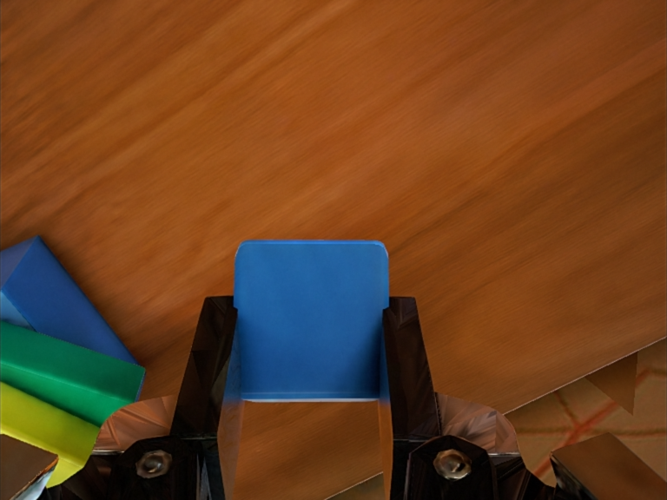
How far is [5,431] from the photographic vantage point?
16.2 cm

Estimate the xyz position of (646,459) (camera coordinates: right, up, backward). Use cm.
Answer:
(10.5, -7.0, -22.9)

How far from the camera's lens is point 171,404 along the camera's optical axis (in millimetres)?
110

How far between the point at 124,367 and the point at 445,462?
0.120 m

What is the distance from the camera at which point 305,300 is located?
0.126 meters

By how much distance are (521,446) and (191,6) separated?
0.623 feet

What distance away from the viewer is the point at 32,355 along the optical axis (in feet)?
0.579

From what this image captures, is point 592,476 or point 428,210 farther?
point 428,210

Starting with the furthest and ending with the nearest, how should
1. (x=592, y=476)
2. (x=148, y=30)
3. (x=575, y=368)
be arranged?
(x=575, y=368) > (x=148, y=30) > (x=592, y=476)

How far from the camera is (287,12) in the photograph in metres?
0.173

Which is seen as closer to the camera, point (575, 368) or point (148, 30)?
point (148, 30)

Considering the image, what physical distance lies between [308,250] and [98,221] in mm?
98

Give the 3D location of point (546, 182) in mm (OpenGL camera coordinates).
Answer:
(62, 20, -199)

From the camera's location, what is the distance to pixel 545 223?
206mm

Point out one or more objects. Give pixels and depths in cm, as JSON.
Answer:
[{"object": "blue block", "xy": [324, 326], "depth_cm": 12.5}]

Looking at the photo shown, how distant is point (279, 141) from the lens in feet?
0.625

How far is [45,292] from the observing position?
0.638 ft

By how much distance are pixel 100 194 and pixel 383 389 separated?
4.60 inches
